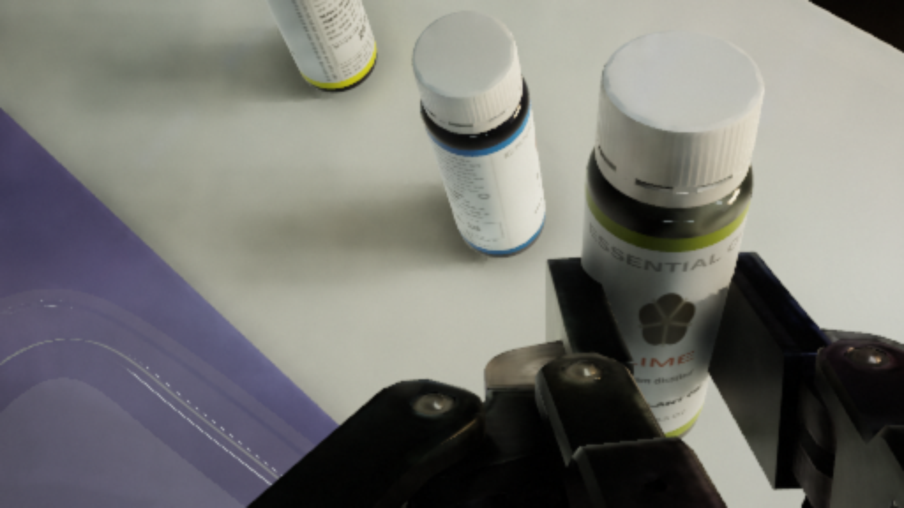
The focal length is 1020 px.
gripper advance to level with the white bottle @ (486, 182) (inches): 2.5
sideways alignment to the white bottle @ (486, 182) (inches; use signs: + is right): -0.9
